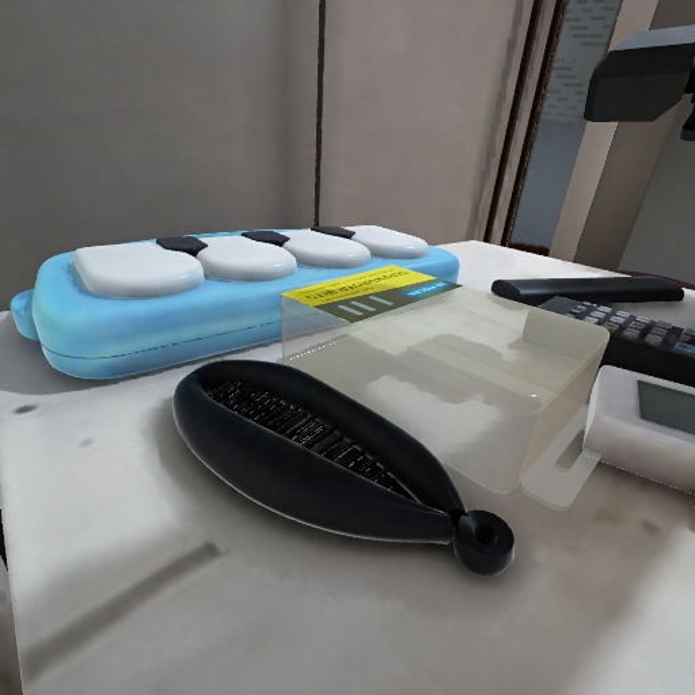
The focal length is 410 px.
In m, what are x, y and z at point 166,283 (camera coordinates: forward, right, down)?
(0.187, -0.083, -0.030)

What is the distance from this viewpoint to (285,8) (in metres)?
0.428

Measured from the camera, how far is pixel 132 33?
1.158 feet

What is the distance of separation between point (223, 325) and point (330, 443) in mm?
93

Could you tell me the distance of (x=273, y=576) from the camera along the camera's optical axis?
0.103 metres

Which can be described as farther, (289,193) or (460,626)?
(289,193)

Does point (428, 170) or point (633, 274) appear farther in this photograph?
point (633, 274)

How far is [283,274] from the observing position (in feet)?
0.731

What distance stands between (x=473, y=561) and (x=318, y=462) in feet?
0.160

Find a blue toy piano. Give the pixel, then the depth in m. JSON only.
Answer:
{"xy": [75, 293], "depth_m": 0.184}

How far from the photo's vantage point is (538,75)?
78.0 cm

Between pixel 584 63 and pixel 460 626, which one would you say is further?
pixel 584 63

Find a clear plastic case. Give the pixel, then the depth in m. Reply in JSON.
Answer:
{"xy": [392, 331], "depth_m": 0.151}

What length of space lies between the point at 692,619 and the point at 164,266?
225 mm

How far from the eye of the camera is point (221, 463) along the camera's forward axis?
12.3 cm

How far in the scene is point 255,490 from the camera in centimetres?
11.6

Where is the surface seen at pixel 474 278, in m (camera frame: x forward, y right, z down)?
(0.360, 0.112, -0.061)

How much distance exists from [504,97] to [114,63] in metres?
0.651

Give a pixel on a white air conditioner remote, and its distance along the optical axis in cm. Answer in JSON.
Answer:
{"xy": [622, 417], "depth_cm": 14.3}

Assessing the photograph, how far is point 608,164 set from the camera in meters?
1.196
